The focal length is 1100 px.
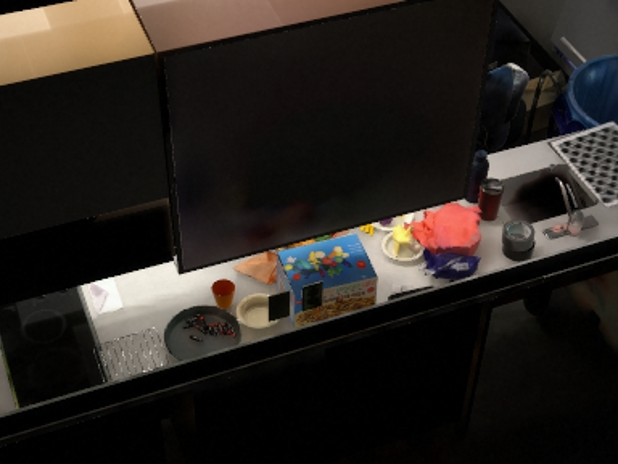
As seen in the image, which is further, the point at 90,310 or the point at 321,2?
the point at 90,310

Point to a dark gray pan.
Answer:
(181, 348)

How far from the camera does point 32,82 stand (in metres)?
2.493

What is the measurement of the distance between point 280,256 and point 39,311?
0.824 m

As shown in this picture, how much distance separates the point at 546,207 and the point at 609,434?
961 mm

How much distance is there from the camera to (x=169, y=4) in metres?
2.712

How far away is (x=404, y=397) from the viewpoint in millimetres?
4029

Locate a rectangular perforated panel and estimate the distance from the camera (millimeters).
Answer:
(597,165), 4208 millimeters

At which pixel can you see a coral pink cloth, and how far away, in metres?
(449, 224), 3.840 metres

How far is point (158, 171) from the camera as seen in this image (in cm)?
281.2

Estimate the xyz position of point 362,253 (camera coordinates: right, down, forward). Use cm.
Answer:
(17.8, 7.2, 362.2)

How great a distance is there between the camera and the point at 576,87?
4.699 m

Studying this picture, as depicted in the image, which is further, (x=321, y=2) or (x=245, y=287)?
(x=245, y=287)

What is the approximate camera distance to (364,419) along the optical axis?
4.029 metres

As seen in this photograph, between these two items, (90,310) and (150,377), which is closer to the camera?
(150,377)

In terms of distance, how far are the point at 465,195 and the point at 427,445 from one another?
139.5cm

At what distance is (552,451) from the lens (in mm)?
4338

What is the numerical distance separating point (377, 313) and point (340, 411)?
0.525 m

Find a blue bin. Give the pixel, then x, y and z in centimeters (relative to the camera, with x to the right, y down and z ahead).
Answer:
(597, 89), at (127.7, -62.9, 483.7)

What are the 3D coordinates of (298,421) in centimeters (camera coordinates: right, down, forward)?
(-3.6, 66.0, 382.5)

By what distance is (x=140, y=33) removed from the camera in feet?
8.594
